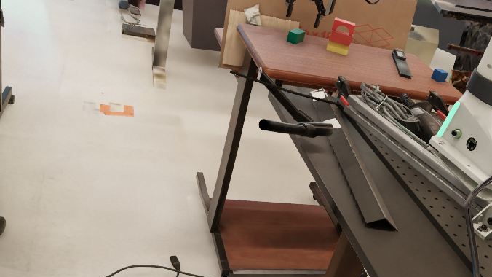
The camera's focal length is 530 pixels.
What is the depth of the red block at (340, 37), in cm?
147.0
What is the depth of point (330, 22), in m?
1.63
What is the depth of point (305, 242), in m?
1.92
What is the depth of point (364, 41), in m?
1.69
